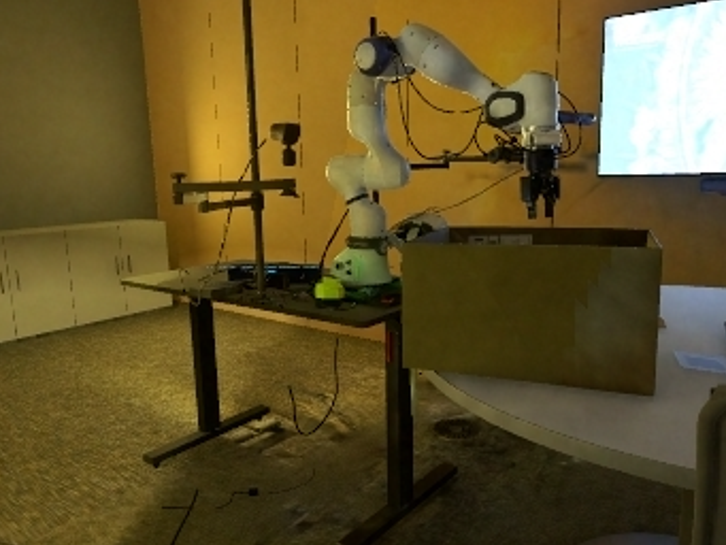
Say the depth of the brown box at pixel <586, 303>. In feet, please. No need to be exact.
=> 3 ft
I wonder if the spot at <322, 407> is further away from the camera than the spot at <488, 341>.
[A] No
[B] Yes
=> [B] Yes
camera to the spot at <575, 299> distance pls
[A] 16 ft
[B] 7 ft
[C] 4 ft
=> [C] 4 ft
